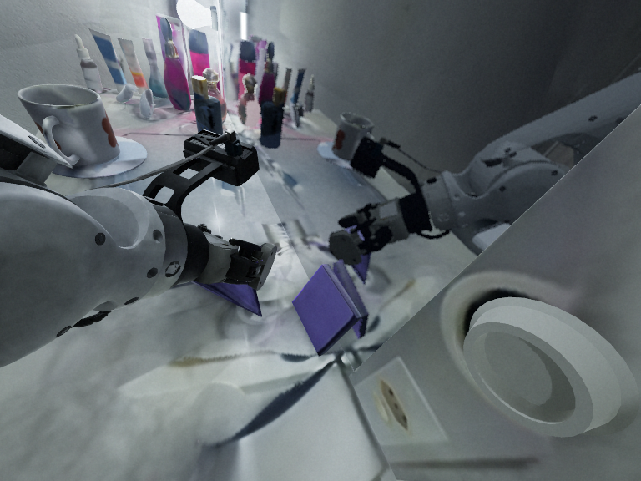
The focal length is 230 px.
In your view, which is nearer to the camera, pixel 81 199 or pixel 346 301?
pixel 81 199

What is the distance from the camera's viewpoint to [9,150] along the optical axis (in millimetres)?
94

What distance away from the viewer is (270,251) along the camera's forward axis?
11.09 inches

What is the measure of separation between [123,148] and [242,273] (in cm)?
42.9

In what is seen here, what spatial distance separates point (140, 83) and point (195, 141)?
24.38 inches

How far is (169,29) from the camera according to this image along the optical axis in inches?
20.32

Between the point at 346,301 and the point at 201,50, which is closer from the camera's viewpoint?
the point at 346,301

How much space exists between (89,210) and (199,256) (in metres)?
0.08

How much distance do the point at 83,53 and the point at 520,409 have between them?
92.4cm

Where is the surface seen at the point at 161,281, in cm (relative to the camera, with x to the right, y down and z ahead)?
(-11.0, 2.9, 16.2)

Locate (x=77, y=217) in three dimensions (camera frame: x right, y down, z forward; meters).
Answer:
(-0.097, -0.009, 0.093)

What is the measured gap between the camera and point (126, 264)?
0.408 feet

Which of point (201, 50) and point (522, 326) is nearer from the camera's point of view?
point (522, 326)

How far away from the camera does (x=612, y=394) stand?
0.252 ft

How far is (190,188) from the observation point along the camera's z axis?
7.84 inches

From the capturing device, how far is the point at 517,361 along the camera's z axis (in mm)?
101

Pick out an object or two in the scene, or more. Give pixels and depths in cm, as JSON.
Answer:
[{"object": "white flower mug", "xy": [60, 112], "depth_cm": 33.8}, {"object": "magenta perfume bottle", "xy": [182, 103], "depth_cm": 61.1}, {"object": "dropper bottle", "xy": [93, 74], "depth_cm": 57.0}, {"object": "round coaster", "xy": [128, 148], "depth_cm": 45.9}]

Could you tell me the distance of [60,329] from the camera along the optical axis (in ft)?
0.33
